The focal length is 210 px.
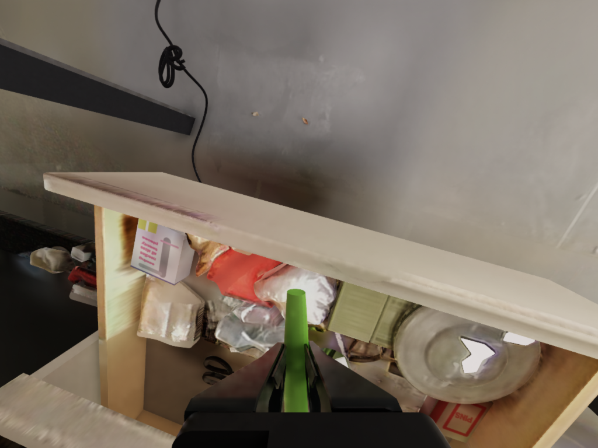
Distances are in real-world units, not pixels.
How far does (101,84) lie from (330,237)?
1.251ft

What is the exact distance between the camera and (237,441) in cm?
5.3

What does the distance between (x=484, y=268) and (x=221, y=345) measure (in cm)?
39.0

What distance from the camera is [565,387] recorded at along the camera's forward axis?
204mm

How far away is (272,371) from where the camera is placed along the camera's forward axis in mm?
87

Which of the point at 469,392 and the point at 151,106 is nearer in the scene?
the point at 469,392

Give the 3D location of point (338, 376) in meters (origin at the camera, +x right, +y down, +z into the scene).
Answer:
(0.015, 0.057, 0.078)

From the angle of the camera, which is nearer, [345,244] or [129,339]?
[345,244]

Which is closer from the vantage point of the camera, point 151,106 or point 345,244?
point 345,244

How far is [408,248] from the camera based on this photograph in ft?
0.854

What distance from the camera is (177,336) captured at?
32.1cm

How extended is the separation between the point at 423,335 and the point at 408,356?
0.034 m

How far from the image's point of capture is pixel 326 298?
26.8 cm

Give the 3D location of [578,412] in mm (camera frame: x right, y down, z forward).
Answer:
(265, 179, 198)

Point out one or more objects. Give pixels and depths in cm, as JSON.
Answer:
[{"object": "translucent packet", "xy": [178, 307], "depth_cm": 31.3}, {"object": "scissors", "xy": [218, 371], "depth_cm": 34.5}]

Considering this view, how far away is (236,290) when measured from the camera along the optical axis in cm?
28.7

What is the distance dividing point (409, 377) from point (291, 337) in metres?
0.230

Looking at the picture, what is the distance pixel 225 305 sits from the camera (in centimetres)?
31.9
